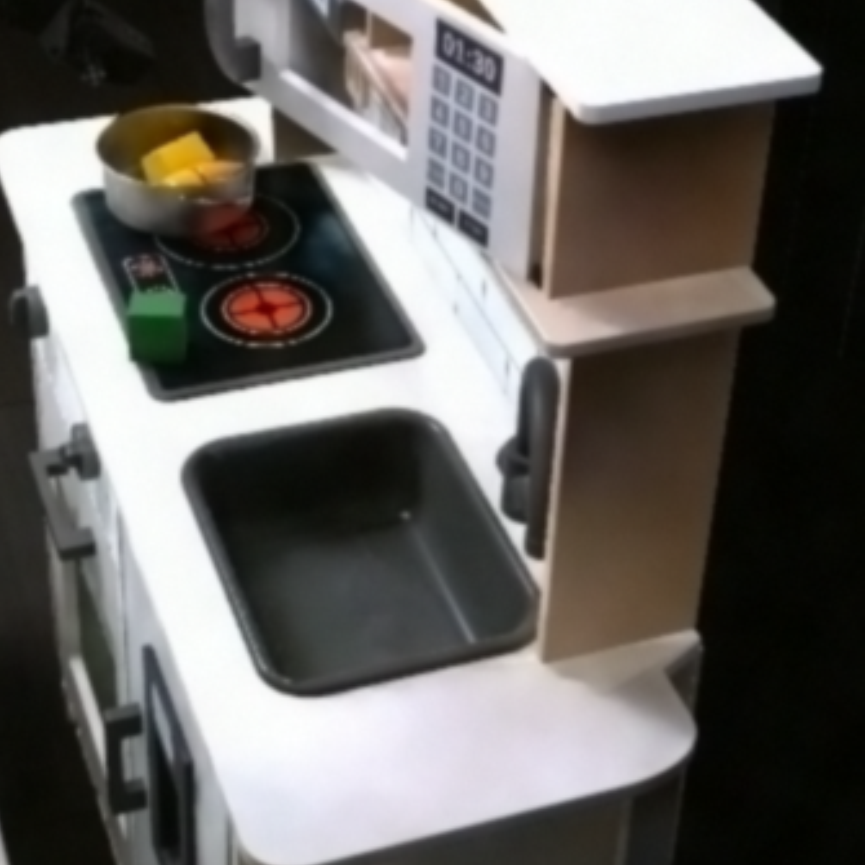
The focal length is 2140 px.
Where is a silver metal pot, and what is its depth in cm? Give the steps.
Position in the image: (241, 145)
Endpoints: (103, 171), (254, 171)
Span in pixels = 254 - 103 = 151 px
Physical span ≈ 11.1 cm
Depth = focal length × physical span / span in pixels = 2140 × 11.1 / 151 = 157.3 cm
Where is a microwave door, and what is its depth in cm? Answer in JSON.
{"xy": [380, 89], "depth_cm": 116.3}
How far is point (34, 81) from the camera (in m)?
2.928
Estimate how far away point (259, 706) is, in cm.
120.5
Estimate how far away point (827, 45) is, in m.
2.368
